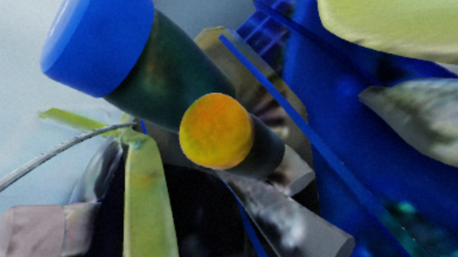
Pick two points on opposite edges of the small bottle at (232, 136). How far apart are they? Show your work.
True size ≈ 3.2 cm
Edge pixels: (209, 167), (250, 114)
Size in the image = √((250 − 209)² + (167 − 114)²) = 67 px
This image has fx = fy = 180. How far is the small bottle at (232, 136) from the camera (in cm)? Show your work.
Depth = focal length × true size / size in the image = 180 × 3.2 / 67 = 8.6 cm
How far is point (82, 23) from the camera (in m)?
0.076
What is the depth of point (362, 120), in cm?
12.1
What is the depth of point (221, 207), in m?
0.147
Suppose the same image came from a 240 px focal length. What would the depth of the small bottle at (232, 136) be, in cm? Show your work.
Depth = focal length × true size / size in the image = 240 × 3.2 / 67 = 11.5 cm
